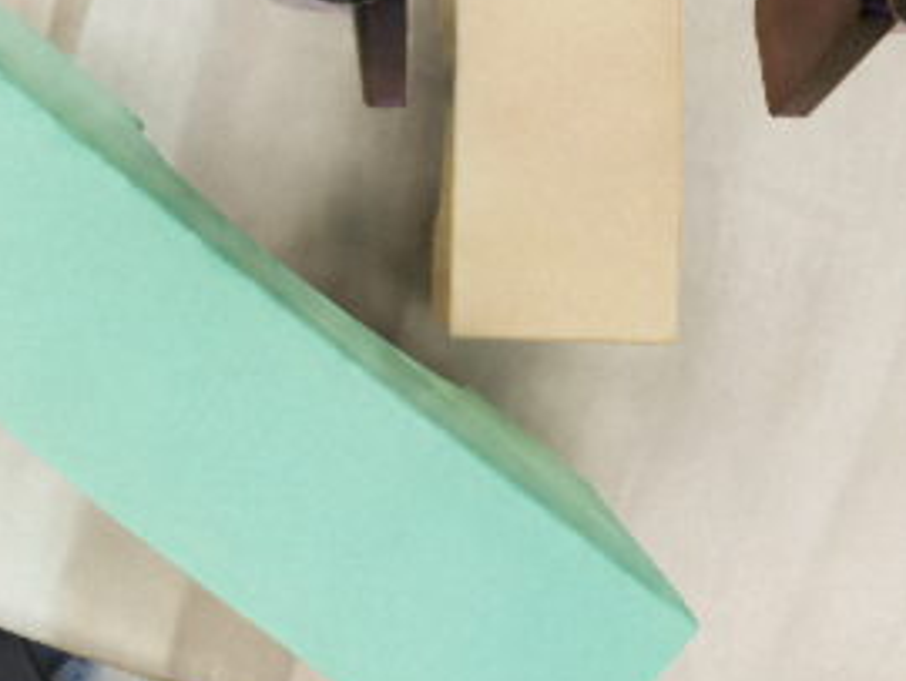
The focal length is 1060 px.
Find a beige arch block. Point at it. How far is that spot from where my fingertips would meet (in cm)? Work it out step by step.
Where the fingertips would meet: pixel (580, 69), depth ≈ 16.8 cm
Beige arch block: pixel (578, 35), depth ≈ 16.4 cm
Forward = object depth − fingertip depth = 16.4 − 16.8 = -0.4 cm
Right of the fingertips ≈ -0.1 cm
Down from the fingertips ≈ -0.5 cm
Straight-line distance = √(forward² + right² + down²) = √((-0.4)² + (-0.1)² + (-0.5)²) = 0.6 cm
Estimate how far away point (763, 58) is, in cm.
16.1
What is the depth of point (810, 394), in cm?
20.7
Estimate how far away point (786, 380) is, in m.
0.21
